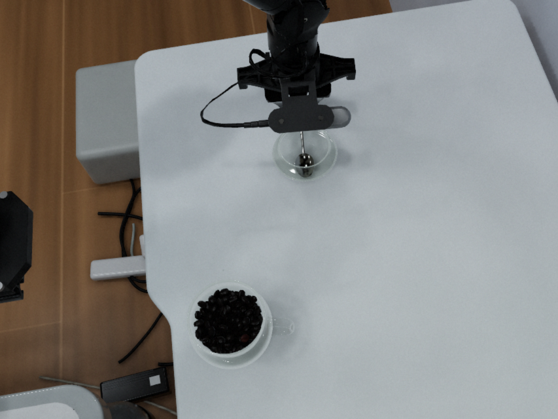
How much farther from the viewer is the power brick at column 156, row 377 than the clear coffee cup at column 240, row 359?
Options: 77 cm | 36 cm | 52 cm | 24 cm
77 cm
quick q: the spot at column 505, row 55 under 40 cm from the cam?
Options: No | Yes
No
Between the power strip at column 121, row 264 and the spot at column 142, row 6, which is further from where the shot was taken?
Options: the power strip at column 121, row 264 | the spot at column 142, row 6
the spot at column 142, row 6
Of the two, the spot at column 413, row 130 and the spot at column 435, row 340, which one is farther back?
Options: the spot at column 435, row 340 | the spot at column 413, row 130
the spot at column 413, row 130
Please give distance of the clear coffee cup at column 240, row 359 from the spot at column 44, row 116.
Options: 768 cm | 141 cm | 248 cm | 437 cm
141 cm
